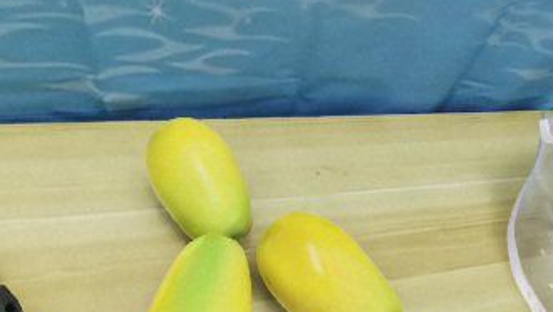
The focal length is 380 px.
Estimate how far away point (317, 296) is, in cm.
23.7
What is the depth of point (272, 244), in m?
0.250
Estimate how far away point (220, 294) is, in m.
0.220
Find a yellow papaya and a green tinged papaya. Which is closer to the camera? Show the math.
Yellow papaya: at (203, 185), depth ≈ 27.1 cm
Green tinged papaya: at (201, 296), depth ≈ 21.5 cm
Compare the depths: 21.5 < 27.1
Closer: green tinged papaya
